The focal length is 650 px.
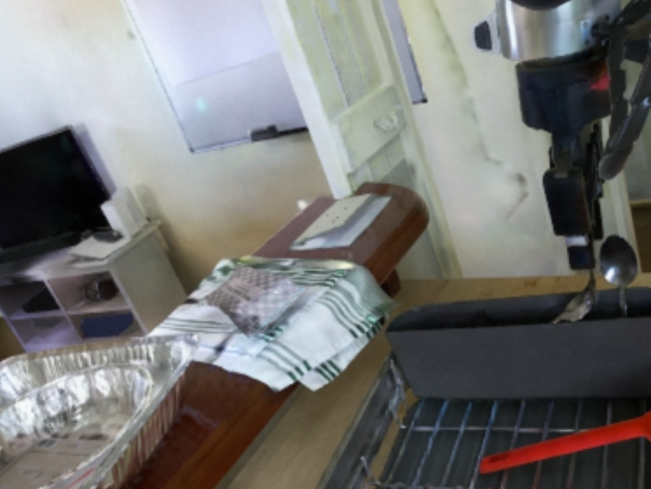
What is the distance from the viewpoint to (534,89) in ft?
1.578

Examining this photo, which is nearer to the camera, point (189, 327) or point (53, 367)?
point (53, 367)

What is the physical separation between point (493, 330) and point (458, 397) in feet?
0.388

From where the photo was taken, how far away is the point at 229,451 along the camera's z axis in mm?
667

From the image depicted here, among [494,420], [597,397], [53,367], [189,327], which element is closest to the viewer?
[597,397]

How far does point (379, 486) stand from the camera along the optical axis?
0.645 meters

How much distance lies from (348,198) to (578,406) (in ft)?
1.996

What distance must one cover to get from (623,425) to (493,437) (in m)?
0.174

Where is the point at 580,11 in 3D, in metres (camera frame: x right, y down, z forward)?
(0.175, -0.160, 0.438)

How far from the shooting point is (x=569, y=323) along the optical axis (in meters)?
0.617

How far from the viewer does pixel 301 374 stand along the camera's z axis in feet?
2.407

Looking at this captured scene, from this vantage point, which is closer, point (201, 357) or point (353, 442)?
point (353, 442)

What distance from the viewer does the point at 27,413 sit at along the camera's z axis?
2.478 feet

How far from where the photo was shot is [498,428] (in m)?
0.679

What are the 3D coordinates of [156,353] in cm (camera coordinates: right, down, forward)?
(-19.4, 12.6, 75.2)

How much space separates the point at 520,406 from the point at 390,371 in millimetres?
152

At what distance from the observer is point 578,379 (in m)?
0.656
